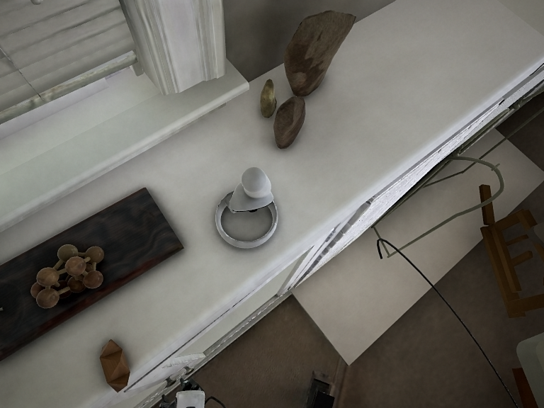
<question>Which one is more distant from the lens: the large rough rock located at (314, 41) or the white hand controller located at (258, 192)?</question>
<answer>large rough rock</answer>
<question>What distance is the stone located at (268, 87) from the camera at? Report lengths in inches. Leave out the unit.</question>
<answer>22.2</answer>
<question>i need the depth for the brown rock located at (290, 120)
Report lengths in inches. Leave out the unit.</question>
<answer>20.7</answer>
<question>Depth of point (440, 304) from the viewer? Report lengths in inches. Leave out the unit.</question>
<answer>67.9</answer>
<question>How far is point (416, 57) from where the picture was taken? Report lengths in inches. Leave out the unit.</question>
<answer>27.3</answer>
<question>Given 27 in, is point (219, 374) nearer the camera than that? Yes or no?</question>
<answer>no</answer>
